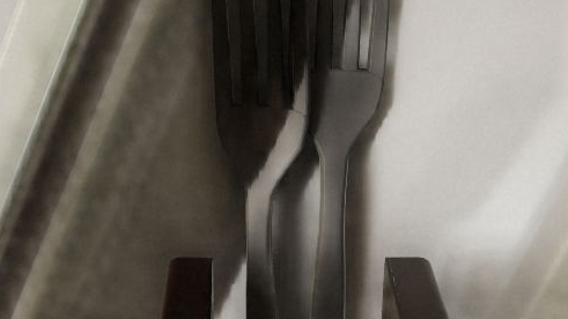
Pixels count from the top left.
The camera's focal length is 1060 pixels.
Is the fork seen at (x=263, y=134) more in the foreground than the surface at (x=86, y=106)? Reply YES or NO.
Answer:
NO
Is the surface at (x=105, y=253) farther from the camera than the surface at (x=80, y=82), or is it the other way around?
Answer:
surface at (x=105, y=253)
Find out if the surface at (x=312, y=167) is farther than 90mm from the camera
Reply YES or NO.
Answer:
YES
Let me know the depth of the surface at (x=324, y=95). In millimeters, please. Number only.
Answer:
163
Distance from camera to the surface at (x=356, y=279): does it exceed 110mm? Reply YES or NO.
Answer:
YES
Along the viewing direction, how far away is the surface at (x=499, y=139)? In millimeters, please. Number only.
Answer:
168
